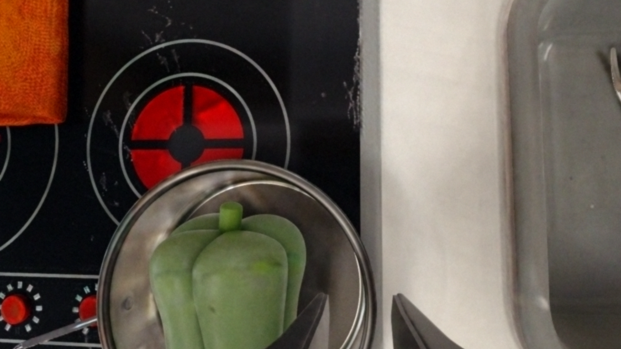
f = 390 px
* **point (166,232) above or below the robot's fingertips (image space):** Above.
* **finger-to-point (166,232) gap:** 9 cm.
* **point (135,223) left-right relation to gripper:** Left.
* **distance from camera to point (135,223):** 14 cm.
